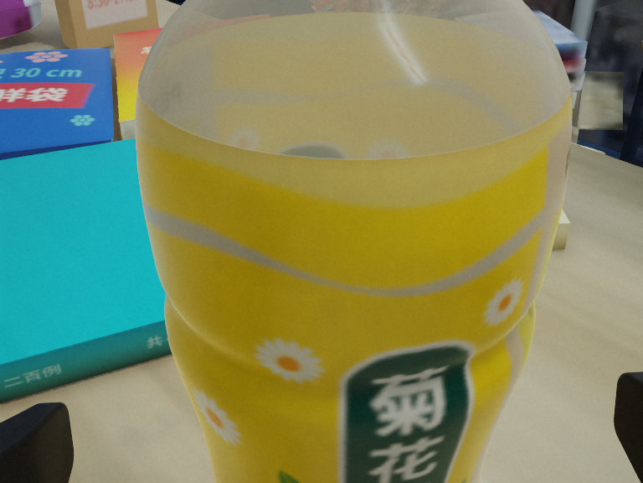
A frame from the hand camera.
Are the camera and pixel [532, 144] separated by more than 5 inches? no
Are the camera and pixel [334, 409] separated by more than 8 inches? no
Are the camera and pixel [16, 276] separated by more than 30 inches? no
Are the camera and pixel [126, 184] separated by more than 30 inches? no
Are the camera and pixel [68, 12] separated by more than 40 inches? no
